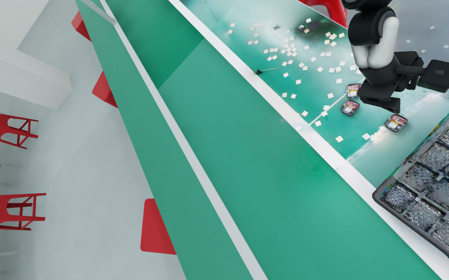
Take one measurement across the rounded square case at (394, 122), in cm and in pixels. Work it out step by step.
Actual size: about 4.7 cm
Endpoints: (388, 129), (402, 116)
Size in pixels = sqrt((402 - 388)^2 + (129 - 116)^2) = 19 px
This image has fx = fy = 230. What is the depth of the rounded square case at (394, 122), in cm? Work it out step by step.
Distance from the camera = focal length * actual size / size in pixels = 230 * 4.7 / 19 = 56.9 cm
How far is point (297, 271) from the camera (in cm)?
62.7
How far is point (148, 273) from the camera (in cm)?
176.6
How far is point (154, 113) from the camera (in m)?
1.11
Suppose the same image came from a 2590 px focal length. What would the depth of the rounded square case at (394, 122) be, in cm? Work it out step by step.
Distance from the camera = focal length * actual size / size in pixels = 2590 * 4.7 / 19 = 640.7 cm
